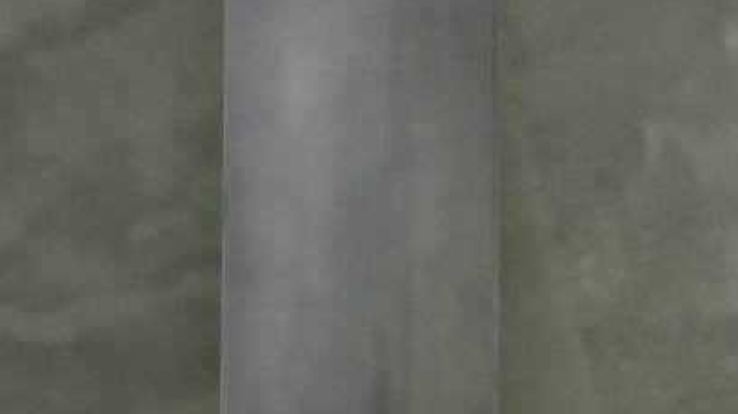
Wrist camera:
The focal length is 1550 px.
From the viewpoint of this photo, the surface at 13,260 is 14.6 cm away.
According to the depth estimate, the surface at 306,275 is 9.0 cm from the camera.
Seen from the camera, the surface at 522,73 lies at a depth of 14.7 cm.
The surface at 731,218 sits 14.4 cm from the camera.
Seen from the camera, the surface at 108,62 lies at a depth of 14.8 cm.
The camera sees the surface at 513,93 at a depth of 14.6 cm.
